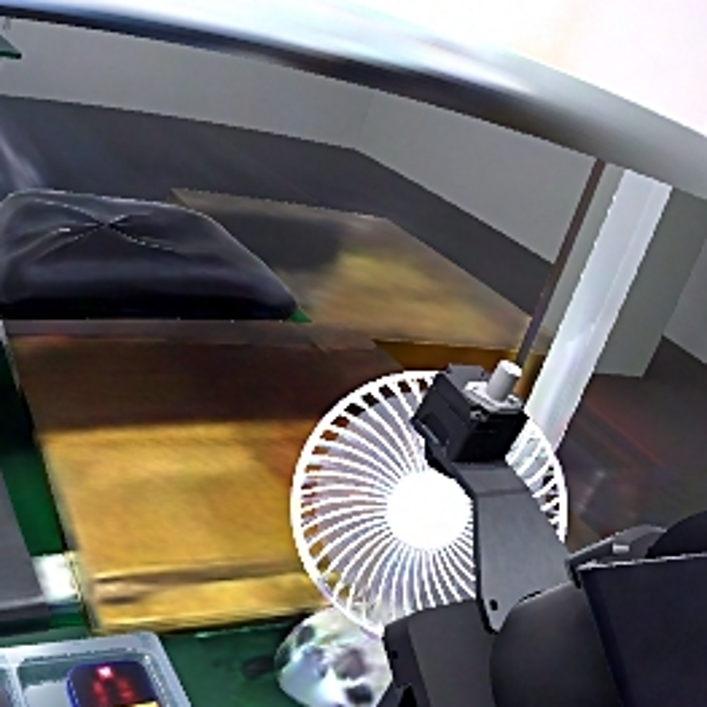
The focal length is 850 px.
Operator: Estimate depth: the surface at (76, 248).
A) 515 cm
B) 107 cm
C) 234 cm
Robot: B
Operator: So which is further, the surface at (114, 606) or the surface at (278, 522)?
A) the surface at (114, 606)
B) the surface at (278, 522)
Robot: B
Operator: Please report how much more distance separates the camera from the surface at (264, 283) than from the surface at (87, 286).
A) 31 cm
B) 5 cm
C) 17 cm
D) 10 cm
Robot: C
